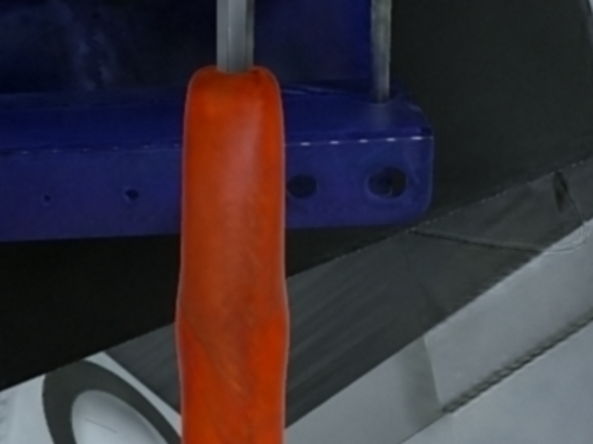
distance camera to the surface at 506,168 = 13.7 inches
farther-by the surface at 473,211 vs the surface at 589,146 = 43.6 inches
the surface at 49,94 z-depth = 11.2 inches
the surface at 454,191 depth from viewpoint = 13.8 inches
